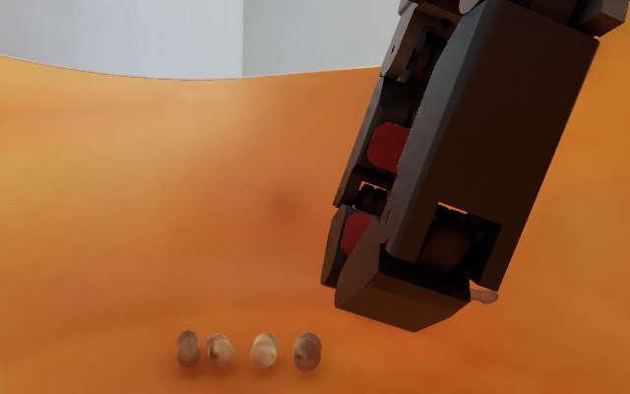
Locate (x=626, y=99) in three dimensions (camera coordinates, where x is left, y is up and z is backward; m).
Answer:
(-0.175, 0.055, -0.245)

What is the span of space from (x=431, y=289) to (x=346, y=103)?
0.249 m

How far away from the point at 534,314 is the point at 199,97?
0.995 feet

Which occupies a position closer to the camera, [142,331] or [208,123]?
[142,331]

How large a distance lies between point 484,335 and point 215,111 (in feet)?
0.893

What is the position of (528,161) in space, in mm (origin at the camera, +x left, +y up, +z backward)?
(-70, 12, -144)

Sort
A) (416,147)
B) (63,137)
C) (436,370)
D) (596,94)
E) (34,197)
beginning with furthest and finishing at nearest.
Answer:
(63,137) > (34,197) > (596,94) > (436,370) > (416,147)

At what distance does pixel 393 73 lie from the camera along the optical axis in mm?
267

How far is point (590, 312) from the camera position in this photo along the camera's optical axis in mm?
233

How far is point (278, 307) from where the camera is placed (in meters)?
0.315

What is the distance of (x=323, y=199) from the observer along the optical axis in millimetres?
363

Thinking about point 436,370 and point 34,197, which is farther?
point 34,197

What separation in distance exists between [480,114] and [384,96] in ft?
0.416

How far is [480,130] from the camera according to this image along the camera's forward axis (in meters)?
0.142

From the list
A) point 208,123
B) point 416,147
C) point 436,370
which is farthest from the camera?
point 208,123

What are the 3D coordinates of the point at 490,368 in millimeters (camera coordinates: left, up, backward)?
(-92, -90, -229)

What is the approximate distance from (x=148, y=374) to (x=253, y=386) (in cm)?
5.3

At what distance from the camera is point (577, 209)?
25.6cm

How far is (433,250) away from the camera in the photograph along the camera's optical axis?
15.5 centimetres

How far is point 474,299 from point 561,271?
0.180 feet

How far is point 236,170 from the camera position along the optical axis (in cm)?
36.9

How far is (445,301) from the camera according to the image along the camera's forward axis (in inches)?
6.49

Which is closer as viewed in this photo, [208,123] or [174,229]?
[174,229]
